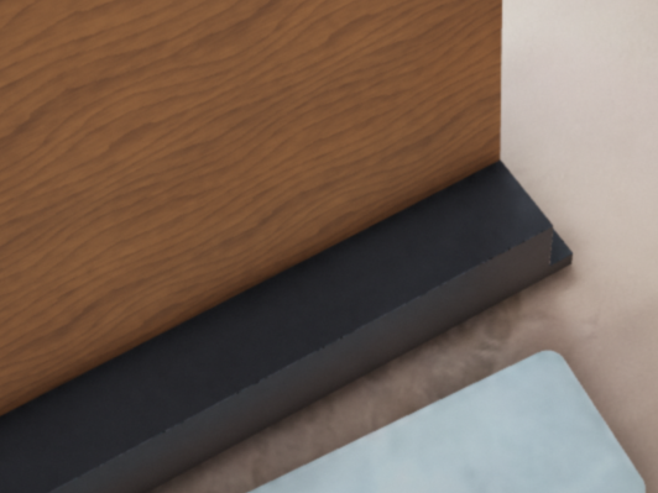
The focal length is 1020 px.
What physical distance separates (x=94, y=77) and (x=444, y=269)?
14.0 centimetres

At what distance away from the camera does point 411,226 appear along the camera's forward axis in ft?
1.145

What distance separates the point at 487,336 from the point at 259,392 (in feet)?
0.282

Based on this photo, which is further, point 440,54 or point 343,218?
point 343,218

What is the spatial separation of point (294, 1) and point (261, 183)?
0.065 meters

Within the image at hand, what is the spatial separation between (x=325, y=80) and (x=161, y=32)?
0.056 m

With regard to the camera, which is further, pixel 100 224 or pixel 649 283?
pixel 649 283

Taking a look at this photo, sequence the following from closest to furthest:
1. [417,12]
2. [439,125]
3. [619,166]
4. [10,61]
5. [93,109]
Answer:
1. [10,61]
2. [93,109]
3. [417,12]
4. [439,125]
5. [619,166]

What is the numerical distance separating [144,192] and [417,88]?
8.7 cm

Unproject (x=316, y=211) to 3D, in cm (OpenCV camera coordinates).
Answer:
(-0.4, -1.1, 33.0)

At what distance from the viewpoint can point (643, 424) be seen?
336 mm

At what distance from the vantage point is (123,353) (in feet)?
1.107

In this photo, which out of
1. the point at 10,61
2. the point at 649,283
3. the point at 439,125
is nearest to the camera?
the point at 10,61

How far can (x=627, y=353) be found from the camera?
35.0 centimetres

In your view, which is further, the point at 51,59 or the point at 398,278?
the point at 398,278

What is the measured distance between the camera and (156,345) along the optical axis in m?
0.337

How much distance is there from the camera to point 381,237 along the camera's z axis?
1.142ft

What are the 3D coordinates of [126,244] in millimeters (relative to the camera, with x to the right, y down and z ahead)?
(-58, -1, 297)

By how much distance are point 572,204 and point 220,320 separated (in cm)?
14.2

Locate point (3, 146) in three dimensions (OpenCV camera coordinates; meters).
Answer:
(-0.078, -0.024, 0.249)

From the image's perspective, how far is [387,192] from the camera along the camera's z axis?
34.1cm

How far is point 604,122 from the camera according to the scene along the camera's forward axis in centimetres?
40.4

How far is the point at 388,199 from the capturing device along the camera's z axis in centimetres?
34.4
